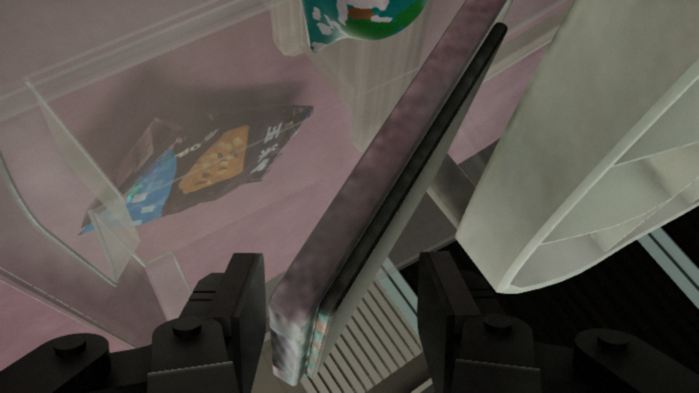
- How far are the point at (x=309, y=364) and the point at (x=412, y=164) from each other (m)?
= 0.084
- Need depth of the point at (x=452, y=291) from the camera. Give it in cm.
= 13.4
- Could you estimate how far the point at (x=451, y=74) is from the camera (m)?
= 0.167
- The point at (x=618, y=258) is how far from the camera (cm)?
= 99.7
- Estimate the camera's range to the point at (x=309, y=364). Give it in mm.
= 211
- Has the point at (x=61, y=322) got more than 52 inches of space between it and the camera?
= No
